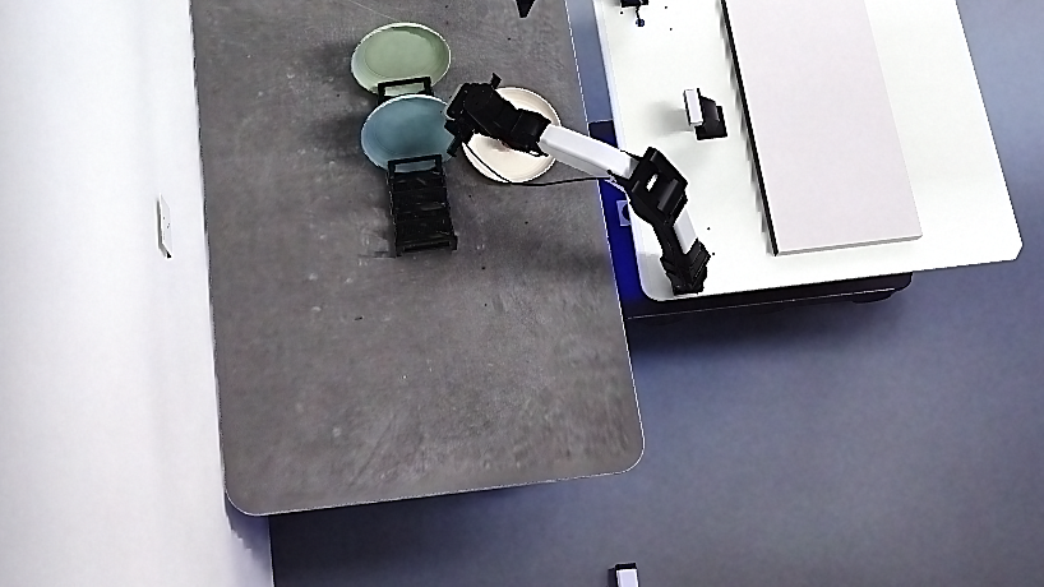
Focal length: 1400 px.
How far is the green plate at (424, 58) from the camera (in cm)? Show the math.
Actual size ≈ 19.3 cm
Edge pixels: (351, 64), (449, 48)
Size in pixels = √((449 − 351)² + (64 − 48)²) = 99 px
Depth = focal length × actual size / size in pixels = 1400 × 19.3 / 99 = 272.9 cm
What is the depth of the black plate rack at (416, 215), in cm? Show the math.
Actual size ≈ 17.9 cm
Edge pixels: (415, 157), (427, 250)
Size in pixels = √((427 − 415)² + (250 − 157)²) = 94 px
Depth = focal length × actual size / size in pixels = 1400 × 17.9 / 94 = 266.6 cm
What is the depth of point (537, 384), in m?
2.59
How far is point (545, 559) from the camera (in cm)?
319.1
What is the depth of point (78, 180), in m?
1.64
